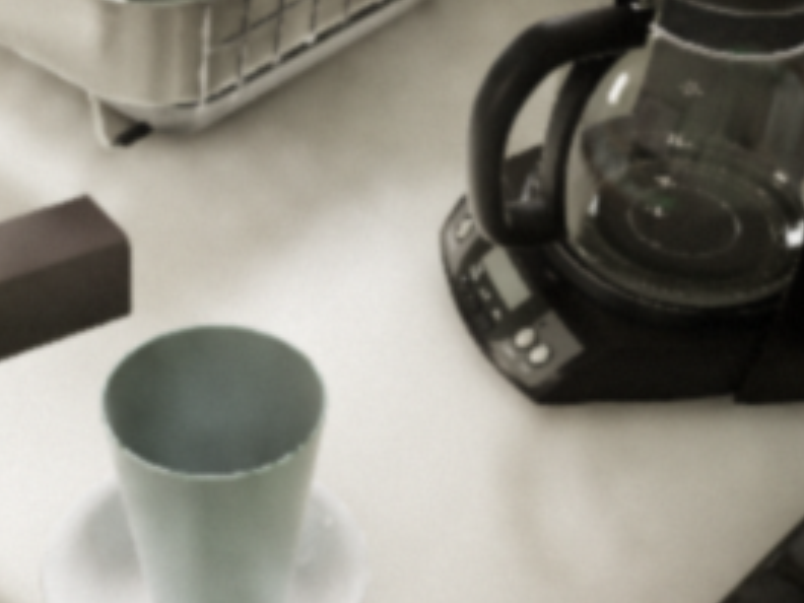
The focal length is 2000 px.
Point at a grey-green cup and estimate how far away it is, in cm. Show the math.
Location: (236, 525)
Endpoints: (116, 472), (307, 510)
Span in pixels = sqrt((307 - 116)^2 + (510 - 472)^2) = 195 px
Real span: about 7.8 cm
Depth = focal length * real span / span in pixels = 2000 * 7.8 / 195 = 80.0 cm
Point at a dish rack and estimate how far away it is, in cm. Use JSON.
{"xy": [269, 4], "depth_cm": 108.7}
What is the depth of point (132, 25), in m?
1.04
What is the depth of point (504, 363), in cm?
99.7
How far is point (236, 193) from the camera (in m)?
1.10
